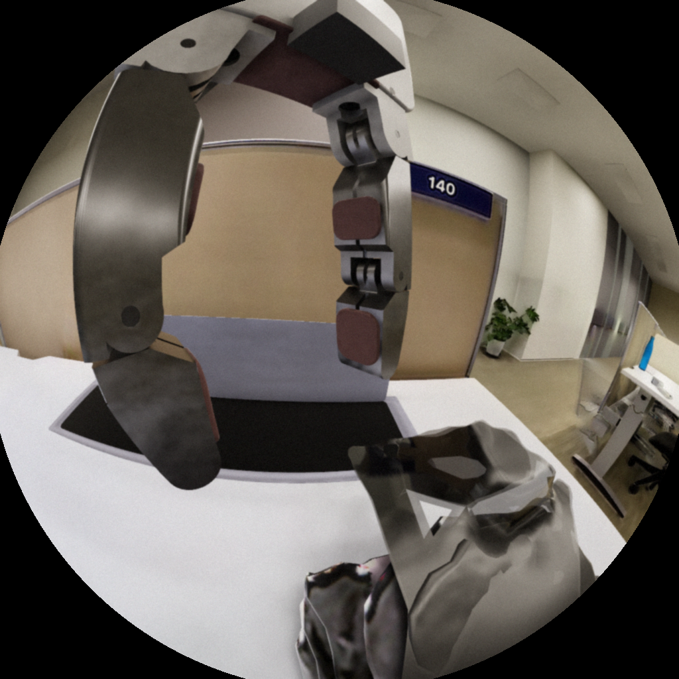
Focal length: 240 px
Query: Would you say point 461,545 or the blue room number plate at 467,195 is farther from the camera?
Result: The blue room number plate at 467,195
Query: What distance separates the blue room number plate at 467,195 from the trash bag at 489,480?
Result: 40.0 centimetres
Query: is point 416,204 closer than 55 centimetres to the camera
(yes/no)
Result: Yes
